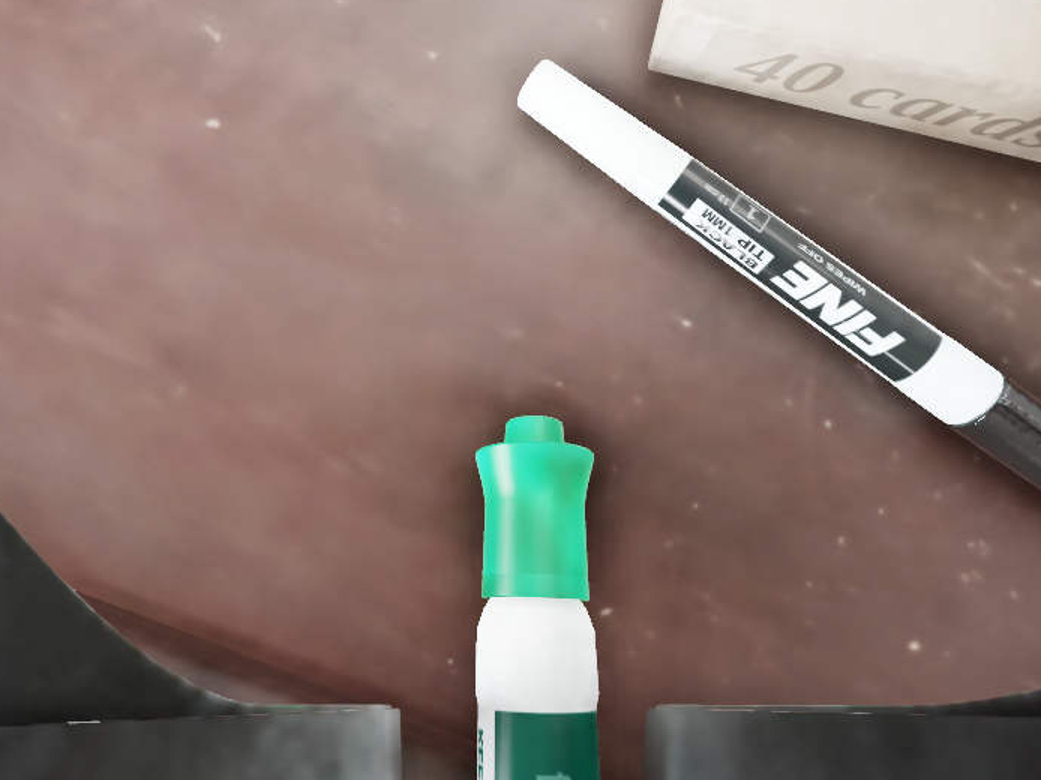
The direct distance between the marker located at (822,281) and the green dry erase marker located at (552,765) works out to 8.0 cm.
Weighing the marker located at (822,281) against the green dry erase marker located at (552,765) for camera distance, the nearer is the green dry erase marker.
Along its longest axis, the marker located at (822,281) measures 8.9 cm.
